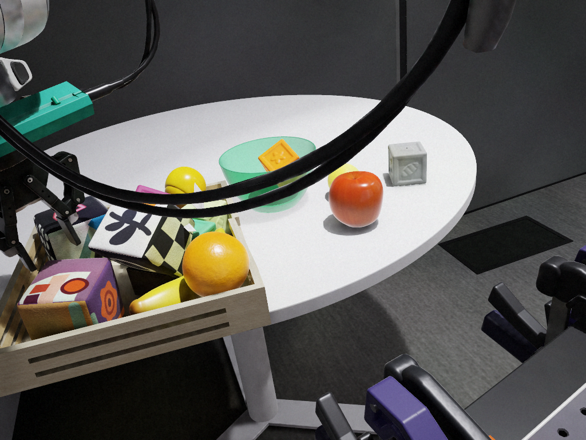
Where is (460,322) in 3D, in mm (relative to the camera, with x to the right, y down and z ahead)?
(539, 328, 1547)

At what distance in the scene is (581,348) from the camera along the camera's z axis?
1.240 ft

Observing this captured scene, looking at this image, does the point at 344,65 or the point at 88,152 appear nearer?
the point at 88,152

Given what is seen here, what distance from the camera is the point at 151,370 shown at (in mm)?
1522

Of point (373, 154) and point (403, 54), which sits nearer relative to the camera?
point (373, 154)

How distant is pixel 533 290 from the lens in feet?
5.384

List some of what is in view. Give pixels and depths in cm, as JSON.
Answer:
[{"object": "red apple", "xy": [360, 191], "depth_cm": 63.6}, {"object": "gray cube", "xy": [406, 168], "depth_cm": 76.3}, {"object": "large orange fruit", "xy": [217, 251], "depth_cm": 49.1}]

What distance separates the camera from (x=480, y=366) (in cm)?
137.8

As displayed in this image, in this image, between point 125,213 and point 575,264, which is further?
point 125,213

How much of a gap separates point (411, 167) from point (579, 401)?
0.485 m

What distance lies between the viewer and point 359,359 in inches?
57.40

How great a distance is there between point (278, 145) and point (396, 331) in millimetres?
979

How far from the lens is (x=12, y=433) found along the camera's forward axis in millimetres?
1356

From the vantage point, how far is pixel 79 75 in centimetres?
133.0

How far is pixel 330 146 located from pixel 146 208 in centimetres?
15.6

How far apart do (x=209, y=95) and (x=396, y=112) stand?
1.422 meters

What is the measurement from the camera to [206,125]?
3.971ft

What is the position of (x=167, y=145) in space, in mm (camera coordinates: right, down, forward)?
(-288, -172, 1109)
